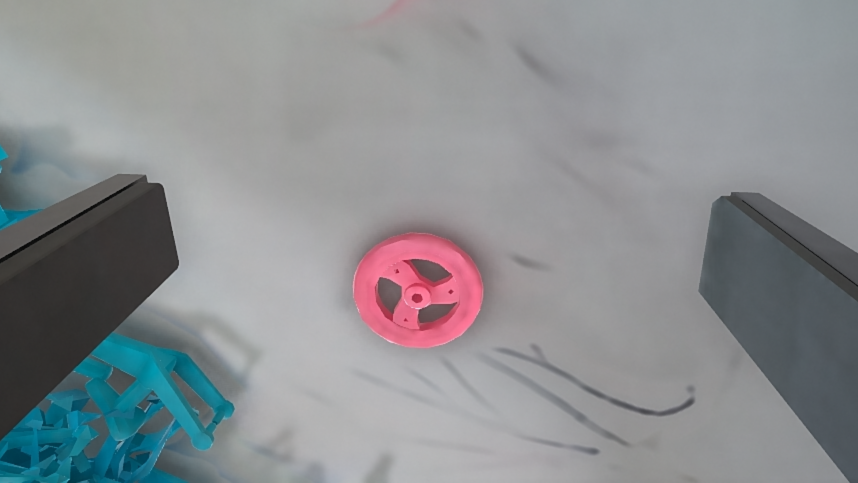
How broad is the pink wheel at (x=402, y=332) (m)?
0.030 metres
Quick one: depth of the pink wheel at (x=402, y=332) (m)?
0.120 metres
